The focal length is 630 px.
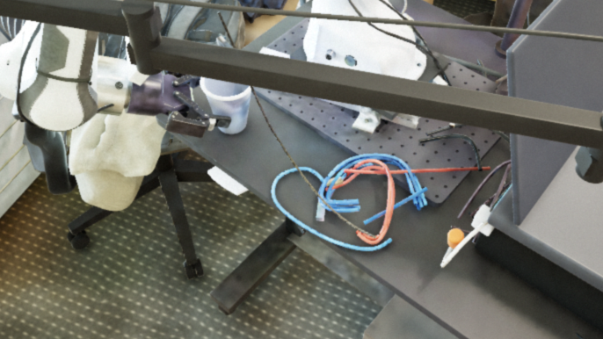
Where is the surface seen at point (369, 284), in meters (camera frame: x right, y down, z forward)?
(0.170, 0.289, 1.564)

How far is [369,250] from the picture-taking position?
3.036 feet

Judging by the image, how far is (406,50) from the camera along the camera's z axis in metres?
1.05

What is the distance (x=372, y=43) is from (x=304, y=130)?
188 mm

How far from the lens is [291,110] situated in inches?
43.38

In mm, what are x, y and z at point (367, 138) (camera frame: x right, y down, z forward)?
(112, -53, 1063)

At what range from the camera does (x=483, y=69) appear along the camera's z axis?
3.881 feet

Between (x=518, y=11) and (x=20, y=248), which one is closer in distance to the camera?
(x=518, y=11)

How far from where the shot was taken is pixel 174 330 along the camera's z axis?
5.224 feet

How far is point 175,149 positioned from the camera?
4.559 ft

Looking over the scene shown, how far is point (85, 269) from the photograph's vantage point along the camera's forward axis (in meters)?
1.70

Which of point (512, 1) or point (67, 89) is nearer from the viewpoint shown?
point (67, 89)

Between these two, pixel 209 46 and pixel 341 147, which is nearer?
pixel 209 46

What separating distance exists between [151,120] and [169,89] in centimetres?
18.8

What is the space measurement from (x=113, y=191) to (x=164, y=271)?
49.9 centimetres

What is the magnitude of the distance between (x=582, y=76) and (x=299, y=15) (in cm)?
54.8

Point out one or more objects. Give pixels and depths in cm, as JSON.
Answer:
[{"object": "cable hank", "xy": [341, 203], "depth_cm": 94.4}]

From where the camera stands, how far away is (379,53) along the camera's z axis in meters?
1.02
